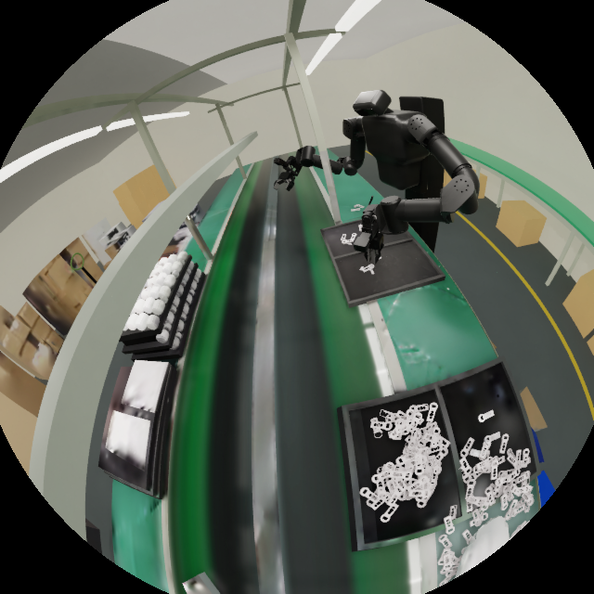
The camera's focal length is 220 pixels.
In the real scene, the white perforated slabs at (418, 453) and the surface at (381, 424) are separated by 133mm, point to point.
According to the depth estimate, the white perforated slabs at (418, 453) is 404mm from the camera.
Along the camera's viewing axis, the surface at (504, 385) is 430mm out.
